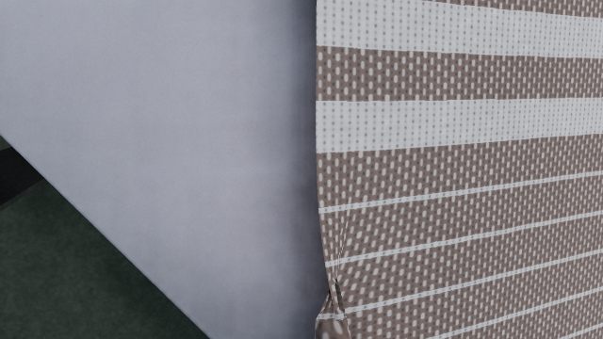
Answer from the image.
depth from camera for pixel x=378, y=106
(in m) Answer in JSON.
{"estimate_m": 0.101}

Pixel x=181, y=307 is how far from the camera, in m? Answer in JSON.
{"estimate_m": 0.114}

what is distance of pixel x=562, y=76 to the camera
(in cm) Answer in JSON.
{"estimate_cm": 12.5}

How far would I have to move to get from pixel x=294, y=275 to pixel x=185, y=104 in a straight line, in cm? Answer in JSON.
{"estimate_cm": 5.3}

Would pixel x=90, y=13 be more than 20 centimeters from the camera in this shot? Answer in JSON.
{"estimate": false}

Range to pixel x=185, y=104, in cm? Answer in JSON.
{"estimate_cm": 10.7}

